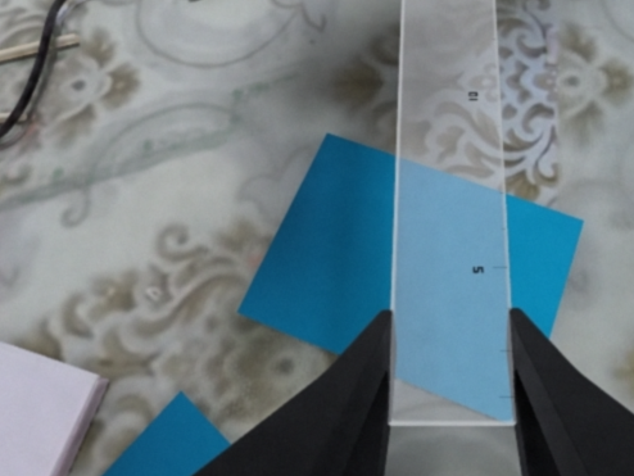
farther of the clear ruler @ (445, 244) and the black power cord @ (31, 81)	the black power cord
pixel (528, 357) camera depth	7.8 cm
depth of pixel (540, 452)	8.5 cm
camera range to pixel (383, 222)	22.7 cm
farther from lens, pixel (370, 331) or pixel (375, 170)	pixel (375, 170)
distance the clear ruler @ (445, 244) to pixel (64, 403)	21.0 cm
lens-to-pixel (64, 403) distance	25.2 cm
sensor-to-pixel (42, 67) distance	31.2 cm
